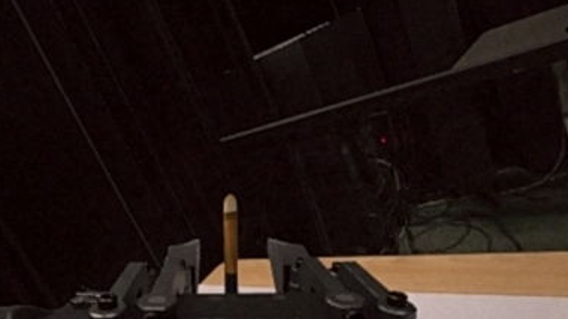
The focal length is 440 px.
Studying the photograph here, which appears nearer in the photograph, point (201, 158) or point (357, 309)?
point (357, 309)

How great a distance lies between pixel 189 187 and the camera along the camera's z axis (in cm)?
187.7

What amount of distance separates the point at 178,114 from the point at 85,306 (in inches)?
65.62

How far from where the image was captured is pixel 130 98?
176.3 centimetres

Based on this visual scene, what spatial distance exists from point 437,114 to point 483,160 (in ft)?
0.982

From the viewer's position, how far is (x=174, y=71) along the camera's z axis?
5.199 feet

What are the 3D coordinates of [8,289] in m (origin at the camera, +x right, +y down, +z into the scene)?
(-0.870, 0.411, 1.268)

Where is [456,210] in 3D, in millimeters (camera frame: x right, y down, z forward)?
(732, 222, 2030)

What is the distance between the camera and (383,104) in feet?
4.148

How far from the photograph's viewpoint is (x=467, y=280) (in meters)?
0.514

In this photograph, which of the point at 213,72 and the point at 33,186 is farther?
the point at 213,72

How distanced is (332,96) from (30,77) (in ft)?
3.853

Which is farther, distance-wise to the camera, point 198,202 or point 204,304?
point 198,202

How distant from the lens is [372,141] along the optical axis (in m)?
2.137

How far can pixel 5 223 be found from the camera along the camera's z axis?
1287 millimetres

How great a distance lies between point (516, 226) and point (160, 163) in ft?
4.584

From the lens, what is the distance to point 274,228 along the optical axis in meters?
2.001
